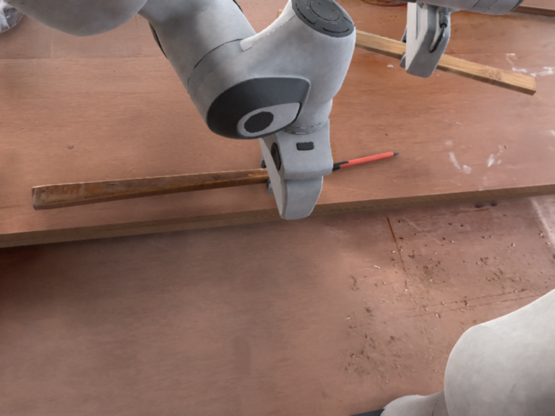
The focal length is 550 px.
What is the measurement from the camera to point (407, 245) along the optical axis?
0.853 meters

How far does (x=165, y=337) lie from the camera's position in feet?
2.324

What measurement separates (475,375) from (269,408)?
1.246 ft

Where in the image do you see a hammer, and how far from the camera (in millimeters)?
(84, 192), 709 millimeters

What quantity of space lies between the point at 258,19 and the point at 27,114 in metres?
0.469

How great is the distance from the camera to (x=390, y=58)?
39.71 inches

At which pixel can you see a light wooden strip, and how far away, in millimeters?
(502, 79), 868 millimeters

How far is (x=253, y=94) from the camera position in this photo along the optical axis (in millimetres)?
531

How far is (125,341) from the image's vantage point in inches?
27.39

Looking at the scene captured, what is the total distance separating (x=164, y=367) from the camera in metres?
0.689

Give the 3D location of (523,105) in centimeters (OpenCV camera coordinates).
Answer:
(45.1, -18.8, 101.5)

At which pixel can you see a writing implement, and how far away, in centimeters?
[358,161], 85.7 centimeters

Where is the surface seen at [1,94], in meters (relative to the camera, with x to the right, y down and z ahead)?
(-0.400, -0.165, 0.801)

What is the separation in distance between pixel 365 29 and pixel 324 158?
0.553m

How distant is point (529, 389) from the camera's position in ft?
1.115

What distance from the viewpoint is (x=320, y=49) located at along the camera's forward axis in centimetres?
54.0

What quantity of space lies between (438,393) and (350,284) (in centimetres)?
23.1

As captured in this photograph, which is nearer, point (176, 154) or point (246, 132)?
point (246, 132)

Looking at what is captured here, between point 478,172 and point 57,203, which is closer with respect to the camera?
point 57,203

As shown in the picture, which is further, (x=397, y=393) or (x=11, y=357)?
(x=397, y=393)
